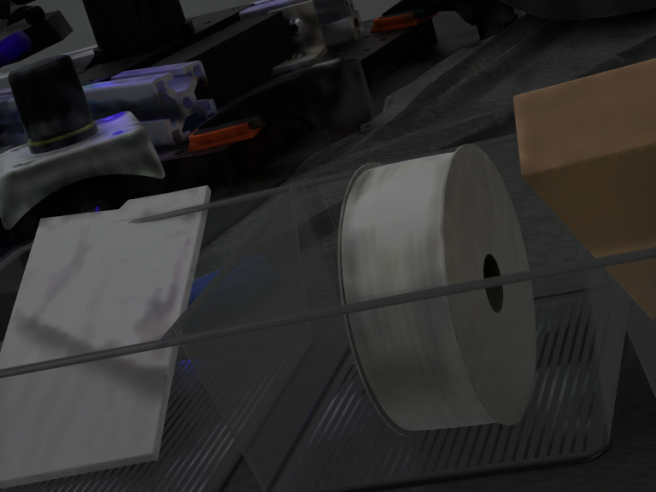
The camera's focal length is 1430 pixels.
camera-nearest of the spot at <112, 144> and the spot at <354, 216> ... The spot at <354, 216>.
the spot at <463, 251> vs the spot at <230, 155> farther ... The spot at <230, 155>.
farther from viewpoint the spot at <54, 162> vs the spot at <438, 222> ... The spot at <54, 162>.
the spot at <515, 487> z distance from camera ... 35.8 cm.
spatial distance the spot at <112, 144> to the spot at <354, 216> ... 36.7 cm.
